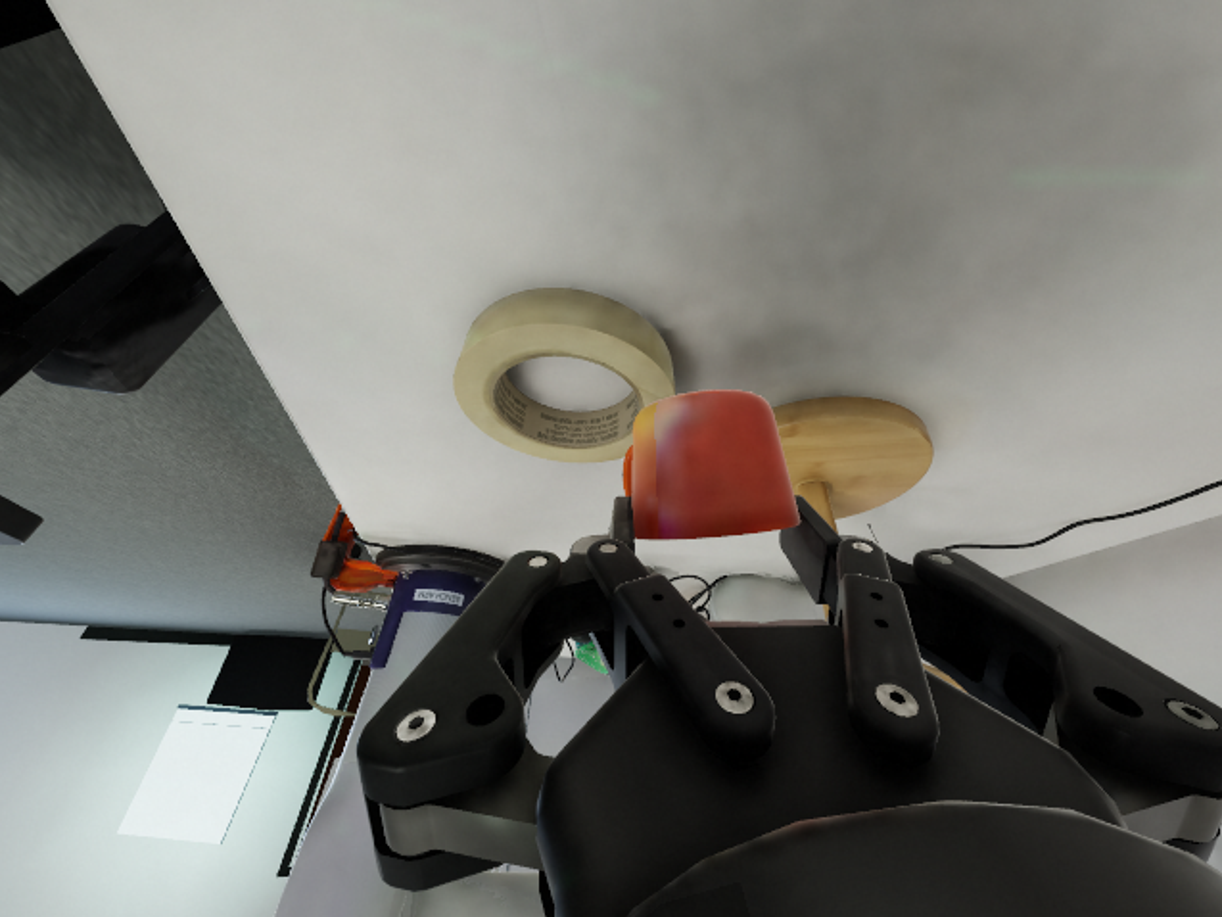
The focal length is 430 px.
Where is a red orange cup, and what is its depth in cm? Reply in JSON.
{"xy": [701, 463], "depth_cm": 12.9}
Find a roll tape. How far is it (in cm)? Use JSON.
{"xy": [538, 325], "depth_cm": 18.2}
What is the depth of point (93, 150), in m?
0.877
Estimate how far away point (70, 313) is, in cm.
25.8
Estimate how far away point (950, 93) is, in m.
0.138
